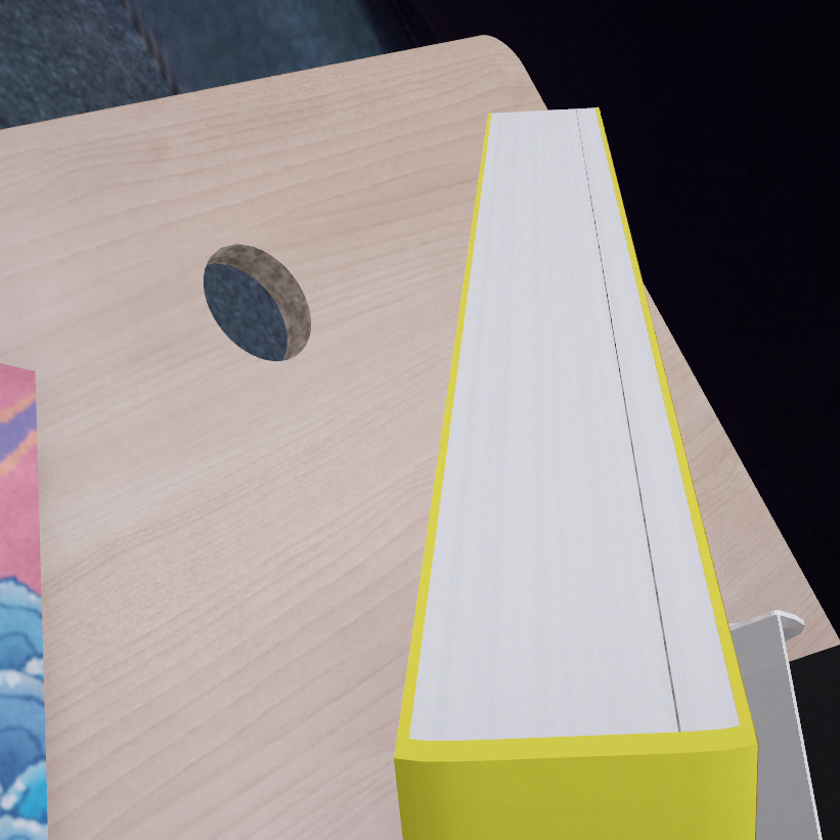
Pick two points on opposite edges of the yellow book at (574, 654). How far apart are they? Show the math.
Physical size ≈ 1.4 cm
Edges: (409, 654), (736, 654)
Apparent size = 736 - 409 = 327 px
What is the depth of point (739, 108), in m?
1.461
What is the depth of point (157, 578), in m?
0.463
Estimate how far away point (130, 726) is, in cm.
43.8
